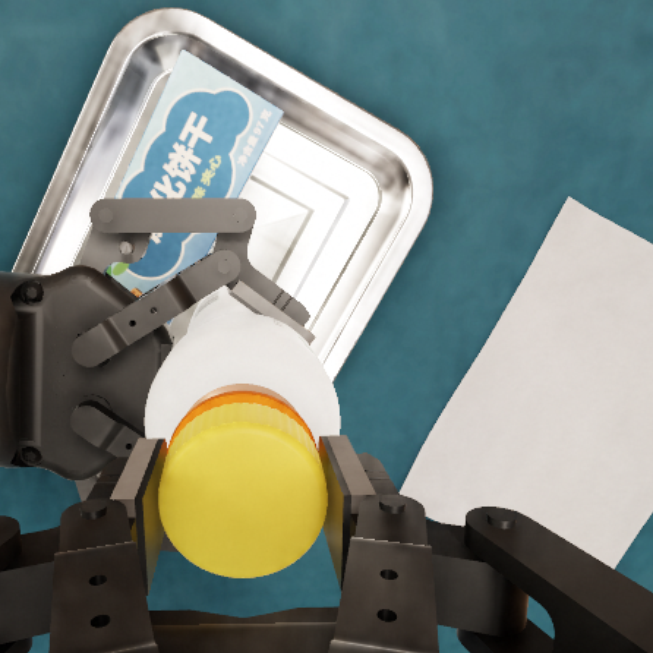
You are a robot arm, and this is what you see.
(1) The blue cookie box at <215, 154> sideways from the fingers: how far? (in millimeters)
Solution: 13 millimetres left
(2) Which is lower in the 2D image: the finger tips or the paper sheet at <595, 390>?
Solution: The finger tips
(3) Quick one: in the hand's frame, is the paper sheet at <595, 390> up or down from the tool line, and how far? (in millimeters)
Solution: 41 millimetres down
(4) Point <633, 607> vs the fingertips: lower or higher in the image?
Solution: Lower
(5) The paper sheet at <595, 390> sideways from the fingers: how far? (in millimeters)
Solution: 219 millimetres right
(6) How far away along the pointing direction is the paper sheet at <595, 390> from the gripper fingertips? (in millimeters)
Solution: About 215 millimetres
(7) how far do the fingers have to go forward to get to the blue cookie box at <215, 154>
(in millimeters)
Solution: About 168 millimetres
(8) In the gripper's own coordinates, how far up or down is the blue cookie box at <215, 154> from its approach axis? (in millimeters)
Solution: 94 millimetres up
